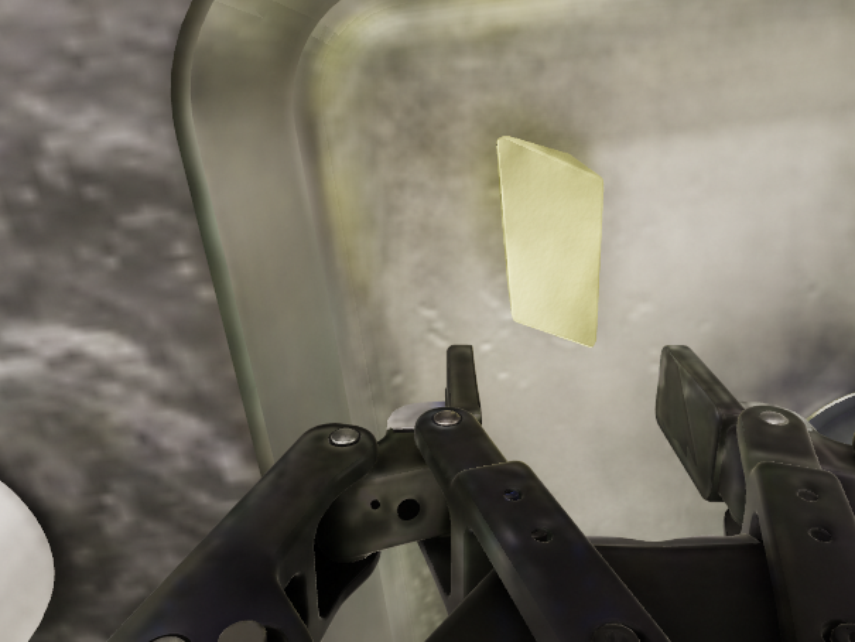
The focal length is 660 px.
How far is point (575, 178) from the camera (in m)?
0.26
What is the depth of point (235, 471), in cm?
17.8
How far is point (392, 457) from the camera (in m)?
0.12
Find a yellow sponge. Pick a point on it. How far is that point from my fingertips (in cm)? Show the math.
Where the fingertips would meet: pixel (564, 374), depth ≈ 17.0 cm
Yellow sponge: pixel (556, 200), depth ≈ 25.6 cm
Ahead = object depth - fingertip depth = 25.6 - 17.0 = 8.6 cm
Right of the fingertips ≈ 1.1 cm
Down from the fingertips ≈ -5.8 cm
Total distance = √(ahead² + right² + down²) = √(8.6² + 1.1² + (-5.8)²) = 10.4 cm
